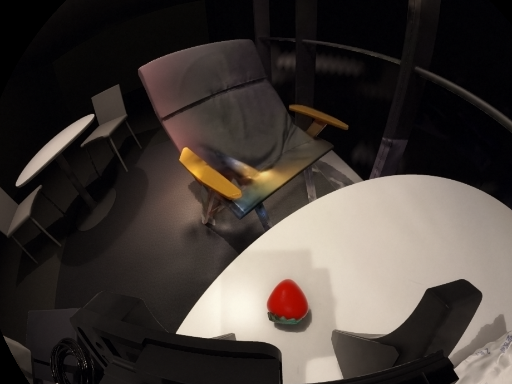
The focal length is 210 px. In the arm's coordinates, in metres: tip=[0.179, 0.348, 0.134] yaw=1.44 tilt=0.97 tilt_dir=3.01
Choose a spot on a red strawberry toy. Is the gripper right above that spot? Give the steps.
Red strawberry toy: at (290, 308)
Going straight down, the gripper lands at: (284, 343)
Gap right in the picture ≈ 0.008 m
Gap up in the picture ≈ 0.033 m
Picture right, in the arm's axes = (cos(yaw), sin(yaw)) = (cos(1.44), sin(1.44)) = (0.130, 0.991)
Picture up, in the arm's axes = (-sin(yaw), cos(yaw)) = (-0.991, 0.130)
Move = gap right × picture right + gap up × picture up = 0.008 × (0.130, 0.991) + 0.033 × (-0.991, 0.130) = (-0.032, 0.012) m
Target = tip + move = (0.179, 0.348) + (-0.032, 0.012) = (0.147, 0.360) m
Distance to move = √((-0.032)² + 0.012²) = 0.034 m
Lined up (within 0.02 m)? 0.034 ≥ 0.02, so no
